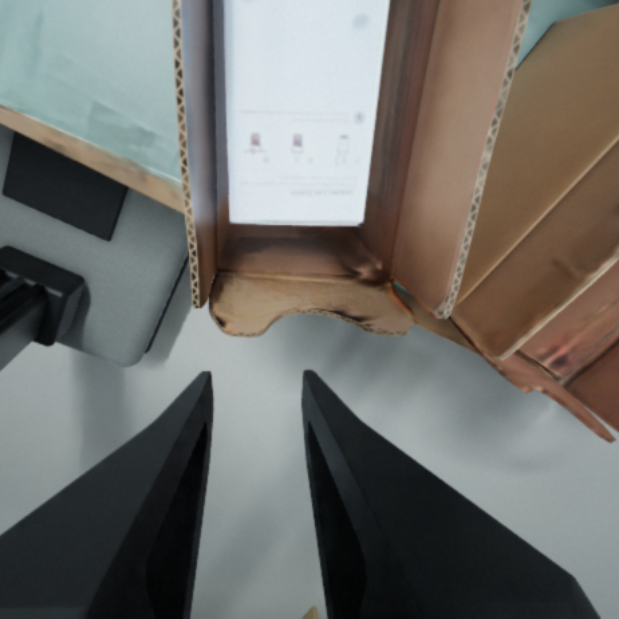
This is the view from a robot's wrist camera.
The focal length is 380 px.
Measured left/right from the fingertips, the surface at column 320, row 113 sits 3.0 cm right.
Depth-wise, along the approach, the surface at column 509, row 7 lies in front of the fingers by 6.6 cm.
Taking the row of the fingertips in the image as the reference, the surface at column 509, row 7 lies above it.
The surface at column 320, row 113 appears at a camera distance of 17.7 cm.
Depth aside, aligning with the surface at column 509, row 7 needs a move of 8.3 cm right and 10.3 cm up.
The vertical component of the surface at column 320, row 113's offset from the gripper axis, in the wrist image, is 7.0 cm up.
